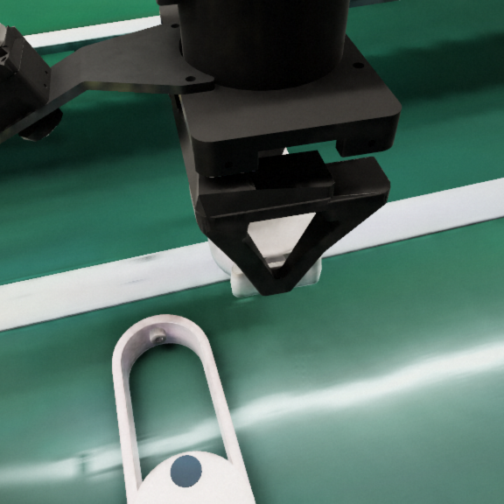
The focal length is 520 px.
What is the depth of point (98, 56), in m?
0.179
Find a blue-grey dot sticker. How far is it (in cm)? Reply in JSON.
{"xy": [187, 475], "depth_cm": 22.5}
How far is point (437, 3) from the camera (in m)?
0.662
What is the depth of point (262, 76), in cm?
16.3
